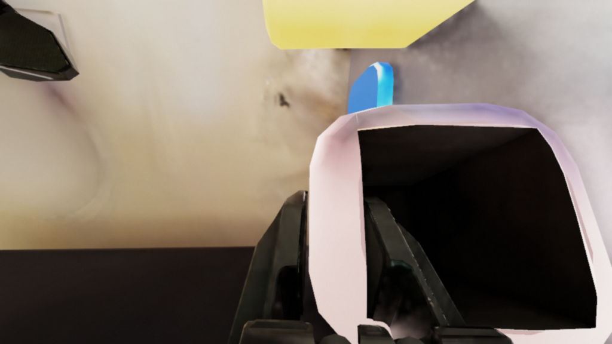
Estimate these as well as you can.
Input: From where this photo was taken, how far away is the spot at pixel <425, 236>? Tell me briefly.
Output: That's 16.6 cm.
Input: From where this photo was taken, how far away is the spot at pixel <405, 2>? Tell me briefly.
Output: That's 14.0 cm.
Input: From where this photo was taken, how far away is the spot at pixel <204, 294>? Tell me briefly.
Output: That's 28.2 cm.
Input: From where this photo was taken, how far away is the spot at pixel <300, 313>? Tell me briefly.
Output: That's 6.7 cm.
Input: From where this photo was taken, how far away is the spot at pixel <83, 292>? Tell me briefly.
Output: That's 27.5 cm.
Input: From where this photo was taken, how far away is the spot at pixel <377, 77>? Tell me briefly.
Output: That's 24.3 cm.
